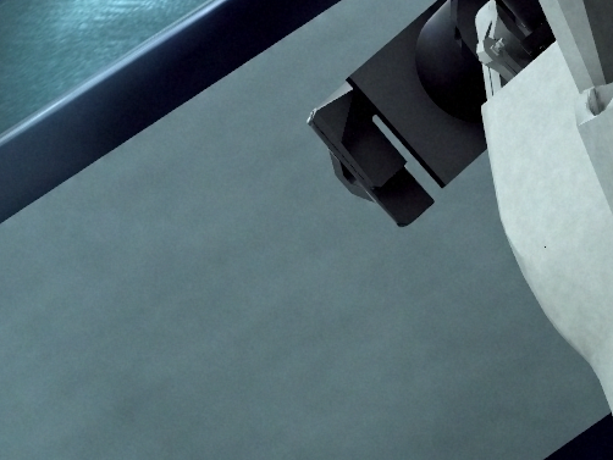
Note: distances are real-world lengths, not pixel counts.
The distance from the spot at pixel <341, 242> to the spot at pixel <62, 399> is 30 cm.
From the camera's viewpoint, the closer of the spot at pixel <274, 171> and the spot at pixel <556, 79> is the spot at pixel <556, 79>.
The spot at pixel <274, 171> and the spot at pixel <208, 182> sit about 7 cm from each other.
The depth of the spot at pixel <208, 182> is 223 cm.
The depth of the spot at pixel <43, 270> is 222 cm.
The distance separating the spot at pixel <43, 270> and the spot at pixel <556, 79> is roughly 141 cm.
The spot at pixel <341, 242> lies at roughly 211 cm from the camera.
